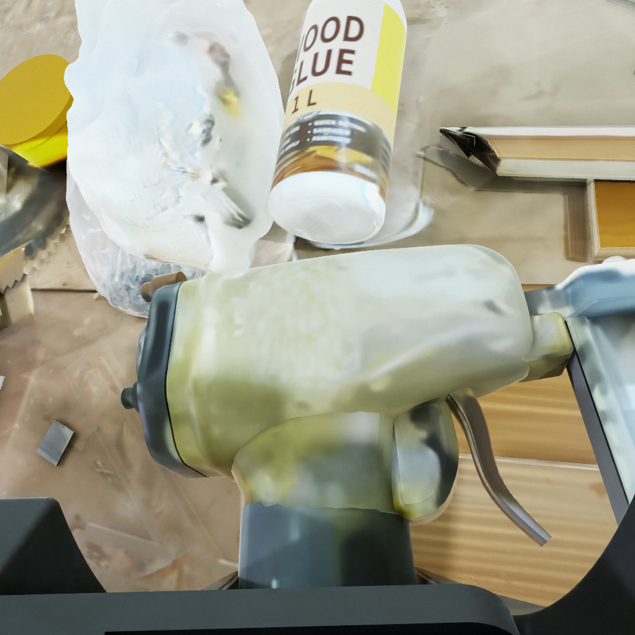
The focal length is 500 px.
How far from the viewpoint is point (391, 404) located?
14.0 cm

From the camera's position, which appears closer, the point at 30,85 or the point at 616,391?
the point at 616,391

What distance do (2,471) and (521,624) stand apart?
16.26 inches

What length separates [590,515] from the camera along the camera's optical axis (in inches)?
9.45

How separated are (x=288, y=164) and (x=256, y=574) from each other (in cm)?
23.9

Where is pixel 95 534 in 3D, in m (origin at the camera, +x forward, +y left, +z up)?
(0.344, 0.152, -0.148)

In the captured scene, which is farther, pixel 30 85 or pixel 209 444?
pixel 30 85

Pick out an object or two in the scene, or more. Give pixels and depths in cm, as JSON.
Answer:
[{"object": "white plastic bag", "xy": [189, 44], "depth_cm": 25.5}, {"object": "glue bottle", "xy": [327, 138], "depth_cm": 29.9}, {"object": "olive green nail gun", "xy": [300, 362], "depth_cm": 14.1}, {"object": "long wooden strip", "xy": [627, 153], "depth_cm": 28.9}]

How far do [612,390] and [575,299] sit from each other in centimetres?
2.8

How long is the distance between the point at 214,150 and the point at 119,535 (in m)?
0.260

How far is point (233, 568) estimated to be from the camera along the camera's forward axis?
312mm

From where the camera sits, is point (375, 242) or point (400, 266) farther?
point (375, 242)

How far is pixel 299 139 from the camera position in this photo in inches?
12.05

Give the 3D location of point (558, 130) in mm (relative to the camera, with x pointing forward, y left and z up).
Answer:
(305, -147, 114)

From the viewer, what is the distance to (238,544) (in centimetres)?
31.6

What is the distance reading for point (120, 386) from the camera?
1.231ft

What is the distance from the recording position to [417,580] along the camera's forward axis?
0.130 meters

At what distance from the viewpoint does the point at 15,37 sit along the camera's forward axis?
552mm
